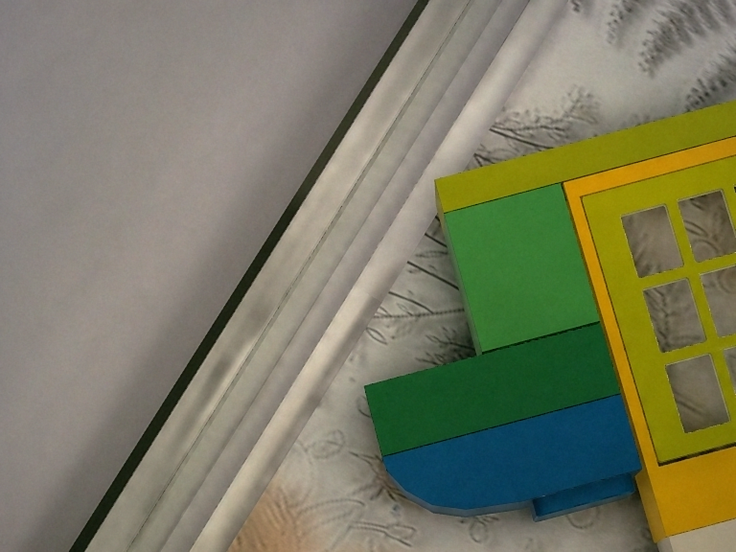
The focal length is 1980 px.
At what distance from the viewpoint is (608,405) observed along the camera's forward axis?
1.674 ft

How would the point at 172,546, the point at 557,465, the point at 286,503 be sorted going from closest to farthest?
the point at 557,465 → the point at 286,503 → the point at 172,546

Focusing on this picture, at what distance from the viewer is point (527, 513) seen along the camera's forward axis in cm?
53.7

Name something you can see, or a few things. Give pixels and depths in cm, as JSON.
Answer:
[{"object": "blue curved toy brick", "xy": [546, 471], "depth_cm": 50.8}, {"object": "dark green toy brick", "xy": [402, 418], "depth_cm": 51.2}, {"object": "olive-yellow toy strip", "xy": [697, 133], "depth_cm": 52.2}]

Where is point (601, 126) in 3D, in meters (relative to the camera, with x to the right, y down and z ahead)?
(0.066, -0.042, 0.556)

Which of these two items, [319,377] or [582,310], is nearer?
[582,310]

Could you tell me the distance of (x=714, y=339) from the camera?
1.680 ft

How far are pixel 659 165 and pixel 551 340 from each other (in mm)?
55

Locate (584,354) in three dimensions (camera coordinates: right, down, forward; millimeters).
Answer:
(56, 20, 513)

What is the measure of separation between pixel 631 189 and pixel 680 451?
0.070 metres

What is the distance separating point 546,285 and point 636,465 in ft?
0.171

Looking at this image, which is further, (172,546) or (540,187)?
(172,546)

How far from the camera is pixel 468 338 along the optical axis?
547mm

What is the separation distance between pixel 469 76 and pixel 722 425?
0.150 metres

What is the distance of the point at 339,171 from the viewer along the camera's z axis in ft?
1.966

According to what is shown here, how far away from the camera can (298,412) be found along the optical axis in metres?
0.556

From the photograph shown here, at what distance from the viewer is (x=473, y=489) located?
50.8 cm

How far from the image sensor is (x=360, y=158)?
600mm
